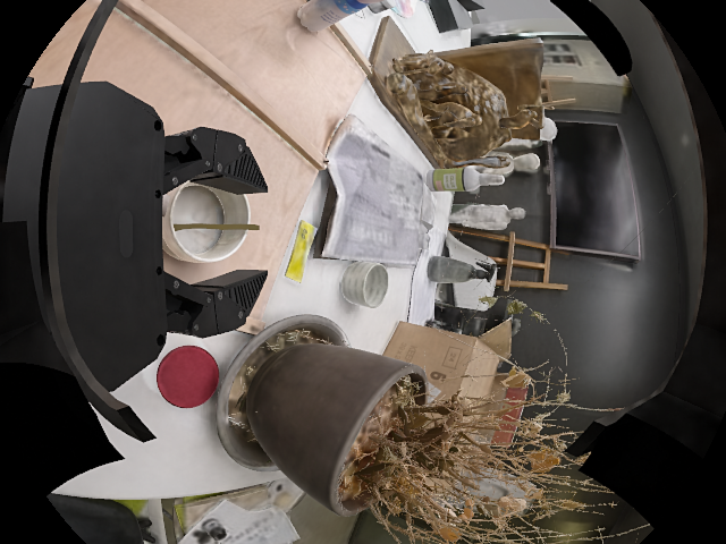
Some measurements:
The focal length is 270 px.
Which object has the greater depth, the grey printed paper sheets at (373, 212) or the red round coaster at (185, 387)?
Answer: That's the grey printed paper sheets.
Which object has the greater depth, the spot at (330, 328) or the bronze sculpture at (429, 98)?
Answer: That's the bronze sculpture at (429, 98).
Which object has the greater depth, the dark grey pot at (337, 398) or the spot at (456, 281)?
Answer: That's the spot at (456, 281).
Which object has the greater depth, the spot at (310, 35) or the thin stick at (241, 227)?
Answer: That's the spot at (310, 35).
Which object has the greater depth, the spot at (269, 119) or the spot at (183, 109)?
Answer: That's the spot at (269, 119).
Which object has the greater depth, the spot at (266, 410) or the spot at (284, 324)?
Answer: That's the spot at (284, 324).
